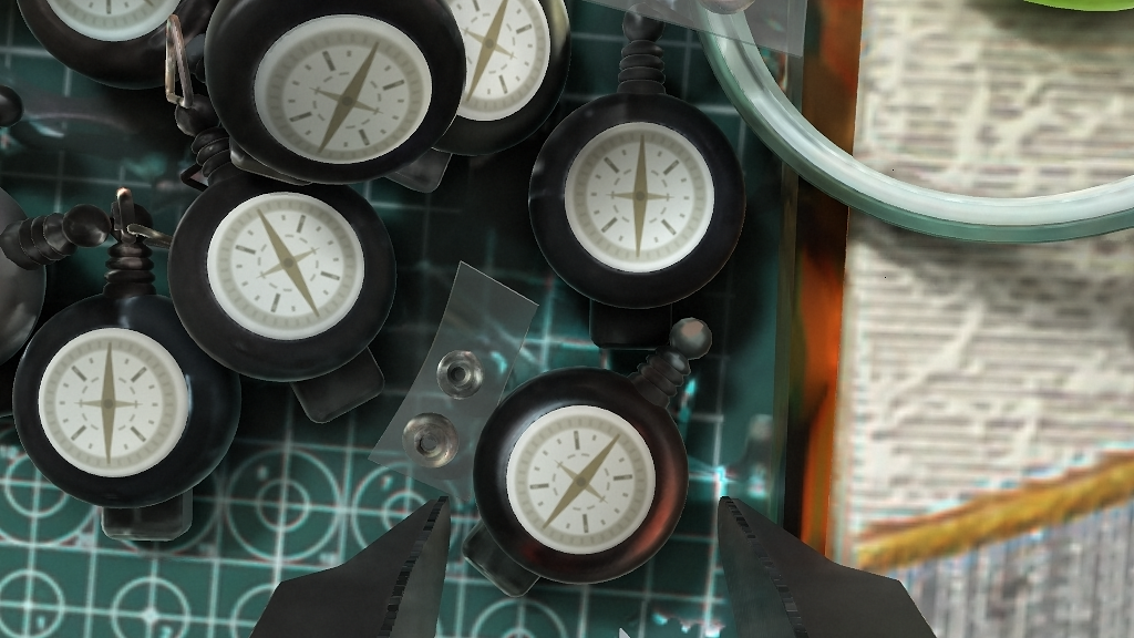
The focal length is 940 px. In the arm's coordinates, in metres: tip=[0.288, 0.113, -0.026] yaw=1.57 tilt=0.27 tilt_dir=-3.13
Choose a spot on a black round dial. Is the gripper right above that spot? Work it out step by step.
Black round dial: at (539, 498)
Going straight down, the gripper lands at: (583, 507)
Offset right in the picture: about -0.006 m
Offset up in the picture: about 0.002 m
Picture right, in the arm's axes = (cos(yaw), sin(yaw)) = (cos(1.57), sin(1.57)) = (0.001, 1.000)
Picture up, in the arm's axes = (-sin(yaw), cos(yaw)) = (-1.000, 0.001)
Move = offset right * picture right + offset up * picture up = -0.006 * (0.001, 1.000) + 0.002 * (-1.000, 0.001) = (-0.002, -0.006) m
Target = tip + move = (0.288, 0.113) + (-0.002, -0.006) = (0.286, 0.107) m
Distance to move = sqrt((-0.002)^2 + (-0.006)^2) = 0.006 m
Lined up (within 0.02 m)? 0.006 < 0.02, so yes
